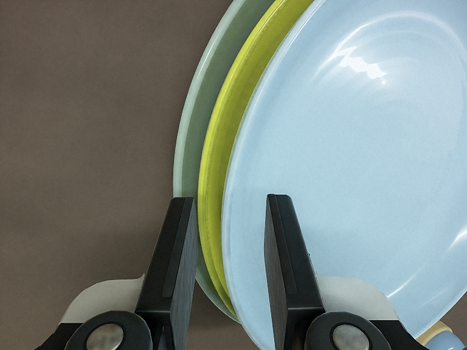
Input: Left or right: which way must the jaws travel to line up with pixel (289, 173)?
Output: Right
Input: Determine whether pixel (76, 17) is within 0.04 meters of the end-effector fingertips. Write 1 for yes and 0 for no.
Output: 0
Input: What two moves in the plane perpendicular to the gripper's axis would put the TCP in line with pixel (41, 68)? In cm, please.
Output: Left by 6.2 centimeters, up by 3.7 centimeters
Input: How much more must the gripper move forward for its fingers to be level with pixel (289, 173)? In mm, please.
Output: 37 millimeters
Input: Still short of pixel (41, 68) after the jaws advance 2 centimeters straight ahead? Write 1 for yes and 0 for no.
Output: 1
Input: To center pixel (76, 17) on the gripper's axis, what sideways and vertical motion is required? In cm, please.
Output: Left by 5.1 centimeters, up by 5.2 centimeters
